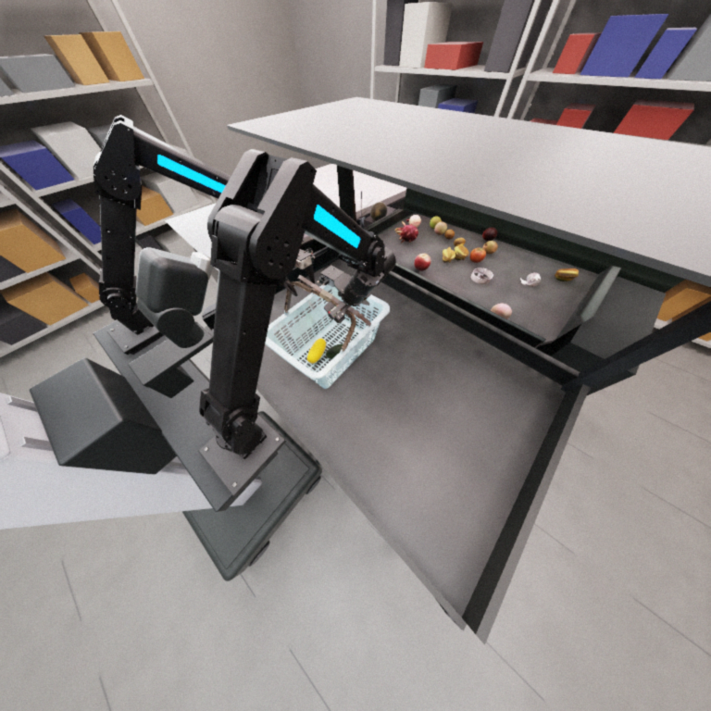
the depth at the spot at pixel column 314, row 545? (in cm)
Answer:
Its depth is about 118.7 centimetres.
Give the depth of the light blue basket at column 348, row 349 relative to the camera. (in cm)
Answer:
It's about 69.7 centimetres away.
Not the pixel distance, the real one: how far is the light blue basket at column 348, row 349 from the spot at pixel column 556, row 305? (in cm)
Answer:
Around 100.6 centimetres.
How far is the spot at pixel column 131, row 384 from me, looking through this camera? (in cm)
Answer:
About 52.9 centimetres from the camera.
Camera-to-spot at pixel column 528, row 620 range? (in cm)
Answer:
Somewhere near 102.5 centimetres.
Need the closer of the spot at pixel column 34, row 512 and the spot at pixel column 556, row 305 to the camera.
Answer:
The spot at pixel column 34, row 512 is nearer.
